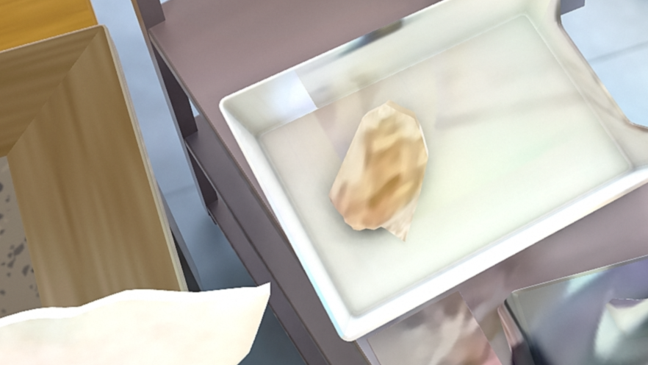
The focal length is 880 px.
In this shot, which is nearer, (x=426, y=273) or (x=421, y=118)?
(x=426, y=273)

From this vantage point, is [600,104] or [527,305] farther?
[600,104]

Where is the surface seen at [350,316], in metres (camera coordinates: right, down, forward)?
(0.024, 0.119, 0.789)

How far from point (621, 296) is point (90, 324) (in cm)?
43.8

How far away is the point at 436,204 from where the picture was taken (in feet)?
2.728

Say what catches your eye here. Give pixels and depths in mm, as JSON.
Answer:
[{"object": "white tray", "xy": [488, 71], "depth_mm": 883}]

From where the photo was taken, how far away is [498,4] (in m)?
0.885

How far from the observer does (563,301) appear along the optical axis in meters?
0.733

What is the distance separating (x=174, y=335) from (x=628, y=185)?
1.488 feet

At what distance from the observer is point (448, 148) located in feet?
2.795

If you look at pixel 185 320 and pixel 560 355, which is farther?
pixel 560 355

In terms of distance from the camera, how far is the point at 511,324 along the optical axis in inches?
29.83

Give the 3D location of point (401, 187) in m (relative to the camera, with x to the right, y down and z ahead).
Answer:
(0.072, 0.004, 0.818)

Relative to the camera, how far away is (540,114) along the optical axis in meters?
0.866

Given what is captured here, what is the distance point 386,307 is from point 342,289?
4.6 centimetres

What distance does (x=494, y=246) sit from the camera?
2.670 ft

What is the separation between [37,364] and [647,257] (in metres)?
0.497

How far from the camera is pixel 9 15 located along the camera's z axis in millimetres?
1152
